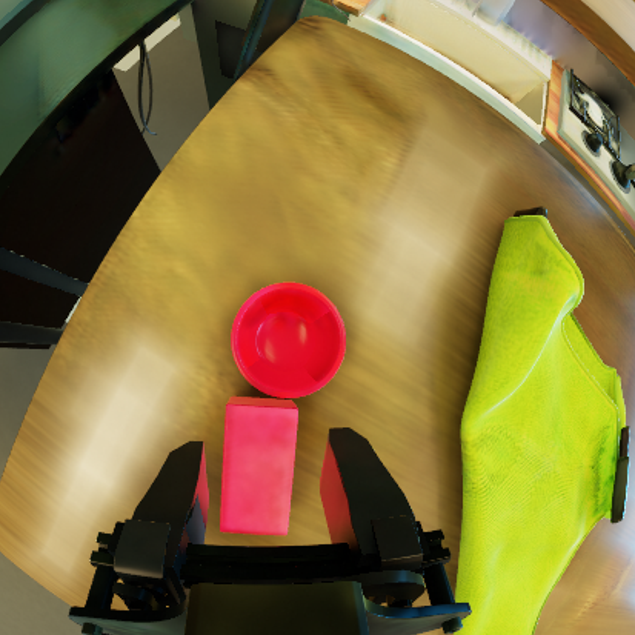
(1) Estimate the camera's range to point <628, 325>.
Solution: 21.7 centimeters
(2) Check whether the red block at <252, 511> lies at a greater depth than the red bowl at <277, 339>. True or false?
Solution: False
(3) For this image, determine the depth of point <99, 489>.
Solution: 14.7 centimeters
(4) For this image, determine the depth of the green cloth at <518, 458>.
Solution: 17.7 centimeters
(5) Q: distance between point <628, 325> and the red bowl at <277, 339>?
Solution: 27.7 centimeters
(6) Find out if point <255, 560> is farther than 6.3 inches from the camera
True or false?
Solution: False
